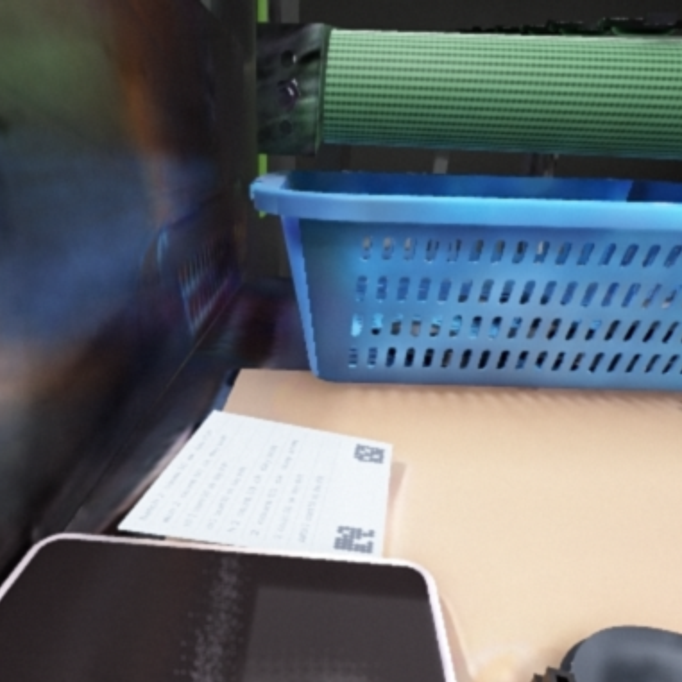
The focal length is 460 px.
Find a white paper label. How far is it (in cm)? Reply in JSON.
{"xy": [262, 464], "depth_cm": 21.2}
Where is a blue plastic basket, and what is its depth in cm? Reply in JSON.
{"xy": [337, 308], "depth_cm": 25.9}
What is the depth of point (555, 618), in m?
0.148
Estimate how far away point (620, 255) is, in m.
0.237
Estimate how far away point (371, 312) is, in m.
0.259
